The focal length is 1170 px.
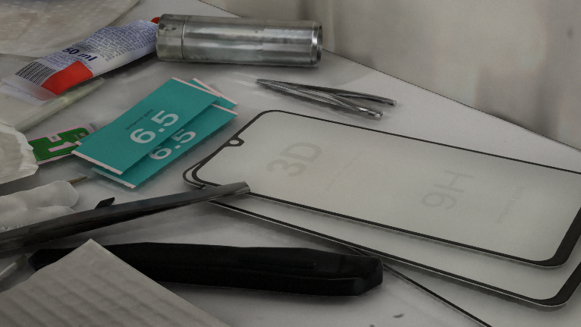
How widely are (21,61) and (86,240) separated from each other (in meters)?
0.181

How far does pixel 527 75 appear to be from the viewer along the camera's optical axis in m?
0.532

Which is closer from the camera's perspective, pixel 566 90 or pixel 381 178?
pixel 381 178

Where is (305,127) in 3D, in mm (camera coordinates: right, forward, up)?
(6, 506, 15)

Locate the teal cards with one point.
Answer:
[146,119]

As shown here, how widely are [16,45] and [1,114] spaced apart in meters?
0.083

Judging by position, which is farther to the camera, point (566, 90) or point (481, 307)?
point (566, 90)

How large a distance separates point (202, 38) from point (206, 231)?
0.157 meters

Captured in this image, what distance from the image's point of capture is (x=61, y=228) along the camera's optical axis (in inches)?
17.46

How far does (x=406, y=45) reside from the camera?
1.853 feet

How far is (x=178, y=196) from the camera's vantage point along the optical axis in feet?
1.485

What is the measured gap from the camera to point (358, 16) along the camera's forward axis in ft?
1.913

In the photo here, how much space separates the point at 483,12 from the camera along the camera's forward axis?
1.745 feet

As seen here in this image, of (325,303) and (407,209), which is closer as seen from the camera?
(325,303)

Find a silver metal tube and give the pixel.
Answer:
(184, 36)

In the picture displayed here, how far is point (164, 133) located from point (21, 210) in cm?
8.4

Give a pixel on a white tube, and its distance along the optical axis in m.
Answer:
[66, 68], 0.564 m

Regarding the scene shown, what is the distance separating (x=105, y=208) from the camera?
0.448 m

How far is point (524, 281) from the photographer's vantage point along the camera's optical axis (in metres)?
0.406

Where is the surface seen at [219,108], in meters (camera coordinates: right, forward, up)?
(-0.032, 0.536, 0.025)
